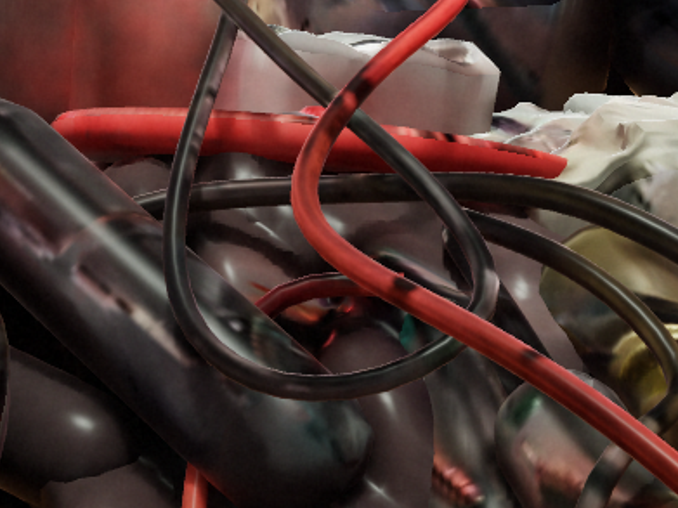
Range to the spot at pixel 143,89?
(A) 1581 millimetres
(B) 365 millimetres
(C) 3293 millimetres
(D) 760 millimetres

(B) 365 millimetres

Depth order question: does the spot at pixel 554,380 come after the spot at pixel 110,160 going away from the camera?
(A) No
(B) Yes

(A) No

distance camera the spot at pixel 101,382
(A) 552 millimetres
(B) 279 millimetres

(B) 279 millimetres

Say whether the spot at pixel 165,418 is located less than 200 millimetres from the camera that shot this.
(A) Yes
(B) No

(B) No

